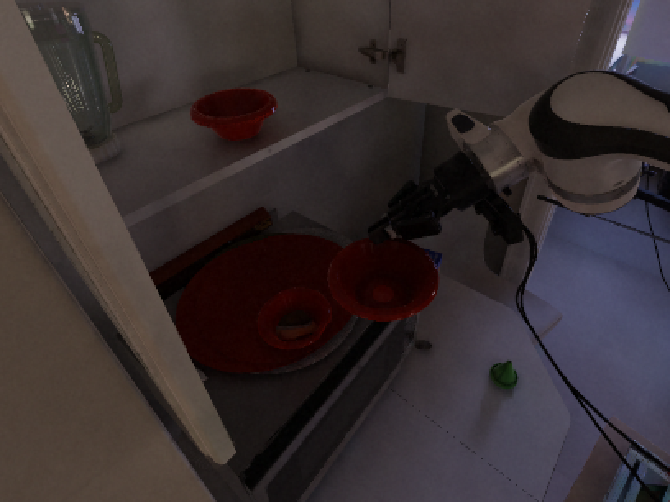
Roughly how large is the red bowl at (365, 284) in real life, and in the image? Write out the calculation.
Actual size ~ 14.5 cm
Opposite edges: (328, 282), (438, 276)
Size in the image = sqrt((438 - 328)**2 + (282 - 276)**2) = 110 px
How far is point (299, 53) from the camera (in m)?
0.99
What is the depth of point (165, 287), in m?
0.93
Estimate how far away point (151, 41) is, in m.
0.73
